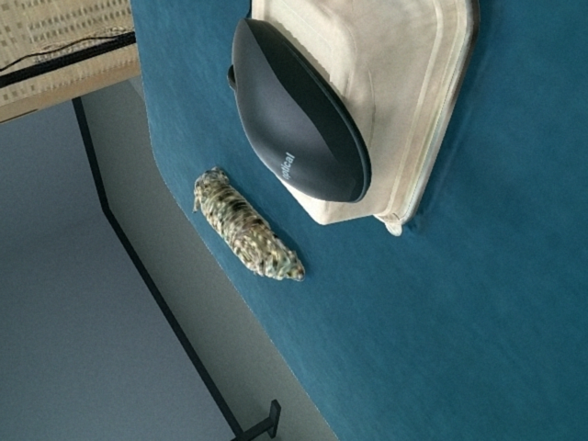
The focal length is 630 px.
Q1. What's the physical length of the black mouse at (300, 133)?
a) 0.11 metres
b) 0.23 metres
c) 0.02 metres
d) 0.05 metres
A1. a

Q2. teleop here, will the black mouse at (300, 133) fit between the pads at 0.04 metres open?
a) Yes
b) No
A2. b

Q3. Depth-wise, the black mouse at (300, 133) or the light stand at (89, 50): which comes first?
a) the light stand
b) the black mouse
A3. b

